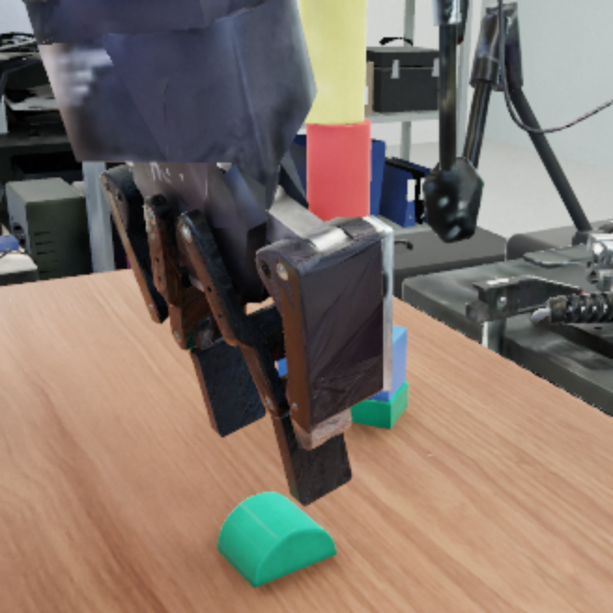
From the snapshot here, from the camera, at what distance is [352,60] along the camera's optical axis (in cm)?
38.6

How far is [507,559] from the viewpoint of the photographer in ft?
1.088

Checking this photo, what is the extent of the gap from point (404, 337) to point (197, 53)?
238mm

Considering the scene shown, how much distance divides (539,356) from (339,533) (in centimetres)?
32.5

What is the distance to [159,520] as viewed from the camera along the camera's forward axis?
360 mm

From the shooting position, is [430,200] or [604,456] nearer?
[604,456]

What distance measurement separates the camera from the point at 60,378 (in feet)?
1.625

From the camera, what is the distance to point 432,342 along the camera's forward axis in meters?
0.539

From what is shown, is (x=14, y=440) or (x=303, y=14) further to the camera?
(x=14, y=440)

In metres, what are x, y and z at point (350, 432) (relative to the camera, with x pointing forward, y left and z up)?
(0.430, -0.022, -0.062)

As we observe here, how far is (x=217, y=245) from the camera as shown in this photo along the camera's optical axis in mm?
264

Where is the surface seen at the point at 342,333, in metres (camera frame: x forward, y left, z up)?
(0.239, -0.010, -0.007)

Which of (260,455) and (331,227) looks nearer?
(331,227)

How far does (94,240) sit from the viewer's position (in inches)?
63.71

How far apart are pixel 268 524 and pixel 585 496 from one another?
0.142m

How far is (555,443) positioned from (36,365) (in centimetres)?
29.2

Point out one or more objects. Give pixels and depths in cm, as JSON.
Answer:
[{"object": "green half round block", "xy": [281, 548], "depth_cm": 31.8}, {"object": "green bar", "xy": [378, 417], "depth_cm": 43.1}]

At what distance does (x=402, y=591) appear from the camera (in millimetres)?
315
